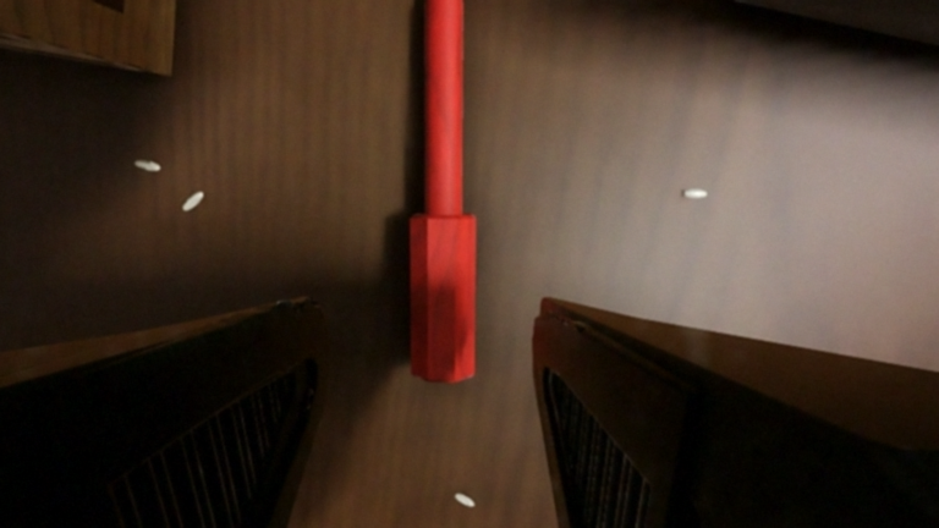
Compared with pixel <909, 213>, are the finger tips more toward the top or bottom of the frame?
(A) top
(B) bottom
(B)
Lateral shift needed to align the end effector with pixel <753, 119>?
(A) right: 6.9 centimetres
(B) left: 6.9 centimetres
(A)
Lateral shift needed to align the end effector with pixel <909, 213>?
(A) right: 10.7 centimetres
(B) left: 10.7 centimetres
(A)
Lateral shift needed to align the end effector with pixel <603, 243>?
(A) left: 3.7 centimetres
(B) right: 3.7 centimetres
(B)
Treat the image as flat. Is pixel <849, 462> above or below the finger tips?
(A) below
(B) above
(A)
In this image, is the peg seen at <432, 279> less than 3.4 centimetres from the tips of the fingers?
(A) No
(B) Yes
(B)
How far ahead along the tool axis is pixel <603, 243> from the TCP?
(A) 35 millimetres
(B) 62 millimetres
(A)
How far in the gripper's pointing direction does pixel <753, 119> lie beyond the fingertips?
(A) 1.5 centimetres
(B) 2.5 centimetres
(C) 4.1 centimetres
(C)
